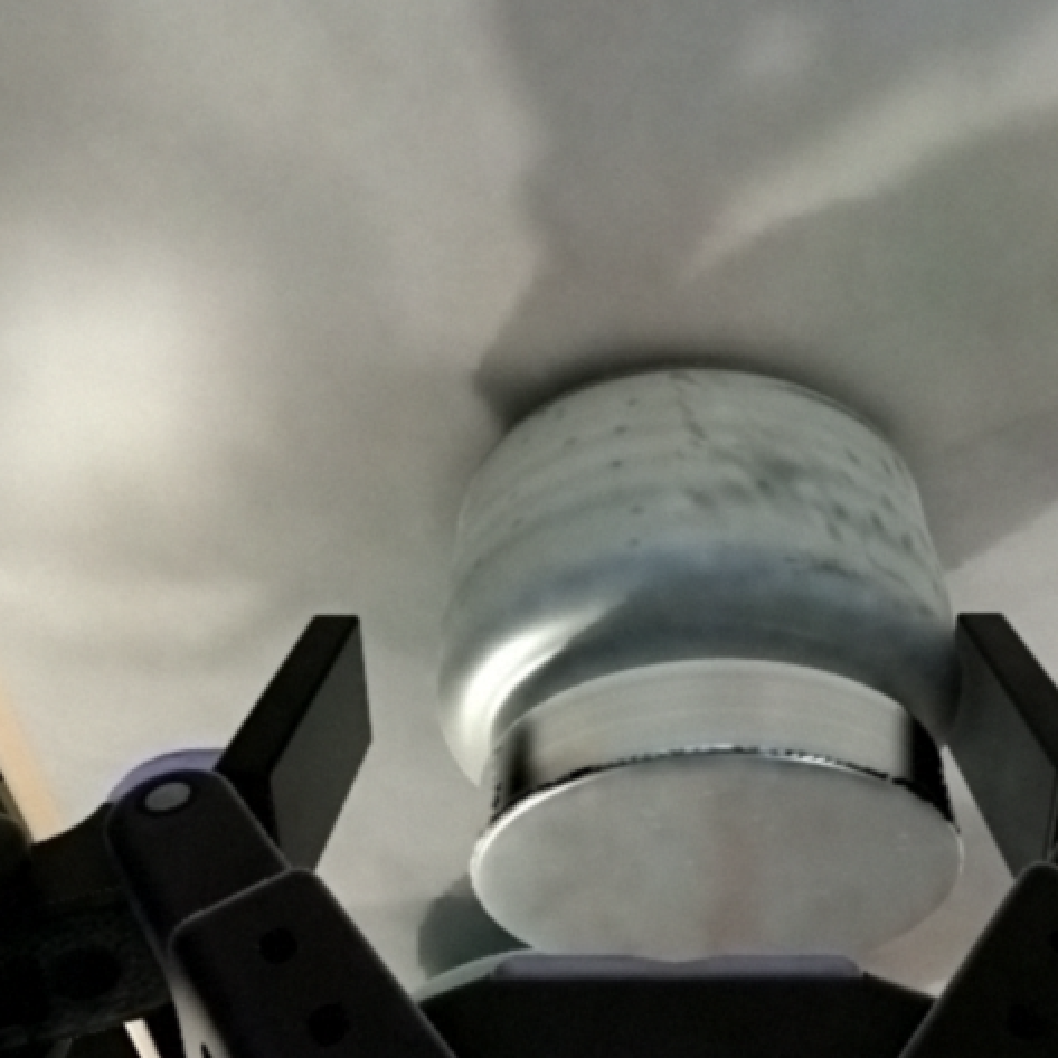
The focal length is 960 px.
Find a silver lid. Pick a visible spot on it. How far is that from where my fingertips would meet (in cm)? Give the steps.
Where the fingertips would meet: at (662, 629), depth ~ 15.5 cm
Silver lid: at (848, 853), depth ~ 11.8 cm
Forward = object depth - fingertip depth = 11.8 - 15.5 = -3.7 cm
Right of the fingertips ~ 2.2 cm
Down from the fingertips ~ 2.0 cm
Total distance = sqrt(forward**2 + right**2 + down**2) = sqrt((-3.7)**2 + 2.2**2 + 2.0**2) = 4.7 cm
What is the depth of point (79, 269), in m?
0.136
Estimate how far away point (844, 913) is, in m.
0.129
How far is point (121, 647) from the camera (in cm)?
19.1
